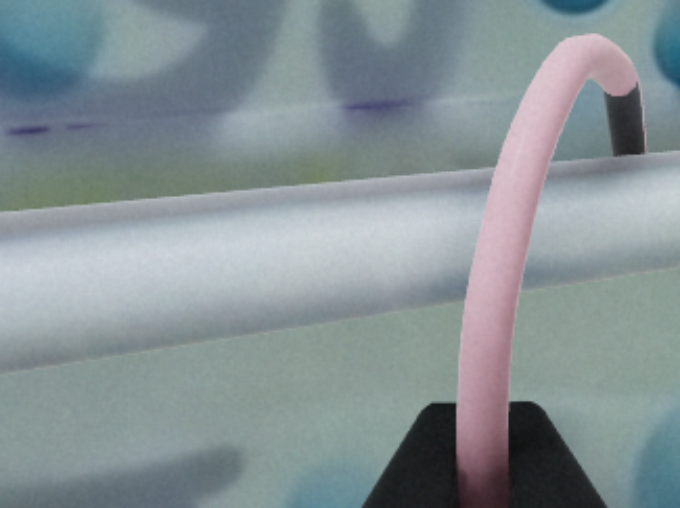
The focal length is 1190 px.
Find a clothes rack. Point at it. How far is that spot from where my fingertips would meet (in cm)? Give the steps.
Where the fingertips would meet: at (482, 453), depth ≈ 11.4 cm
Clothes rack: at (88, 279), depth ≈ 8.9 cm
Ahead = object depth - fingertip depth = 8.9 - 11.4 = -2.5 cm
Right of the fingertips ≈ -2.9 cm
Down from the fingertips ≈ -2.1 cm
Distance = √(ahead² + right² + down²) = √((-2.5)² + (-2.9)² + (-2.1)²) = 4.4 cm
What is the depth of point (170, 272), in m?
0.092
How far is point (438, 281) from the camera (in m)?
0.105
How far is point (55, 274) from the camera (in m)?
0.088
